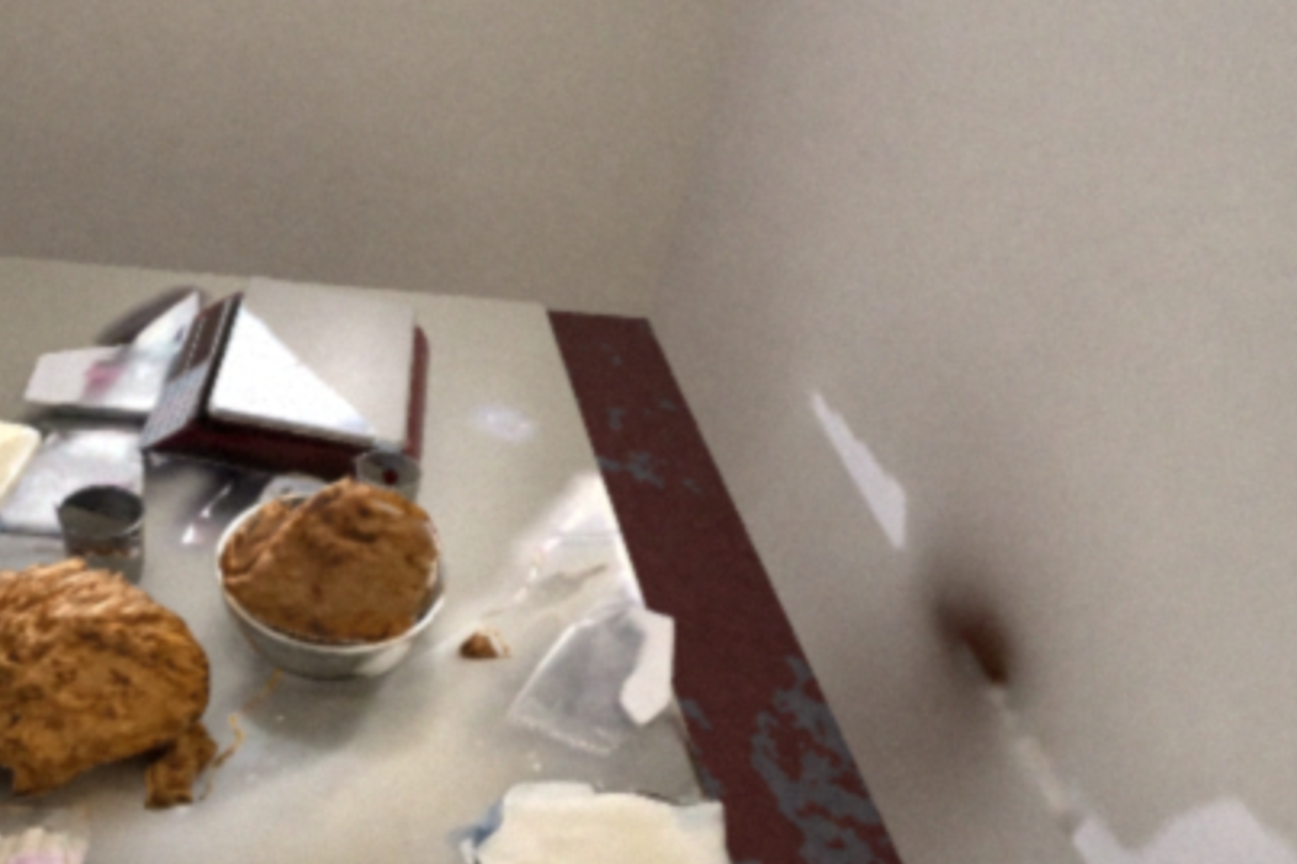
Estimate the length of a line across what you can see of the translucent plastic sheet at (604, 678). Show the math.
Physical size ~ 13.7 cm
Edges: (557, 642), (654, 716)
Apparent size = sqrt((654 - 557)**2 + (716 - 642)**2) = 122 px
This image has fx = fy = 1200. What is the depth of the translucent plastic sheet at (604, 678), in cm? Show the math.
Distance from the camera = focal length * physical size / apparent size = 1200 * 13.7 / 122 = 134.8 cm
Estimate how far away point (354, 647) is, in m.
1.187
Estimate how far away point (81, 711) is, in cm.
106.8
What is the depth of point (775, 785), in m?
2.391
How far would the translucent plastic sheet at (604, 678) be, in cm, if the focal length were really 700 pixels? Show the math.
Distance from the camera = focal length * physical size / apparent size = 700 * 13.7 / 122 = 78.6 cm
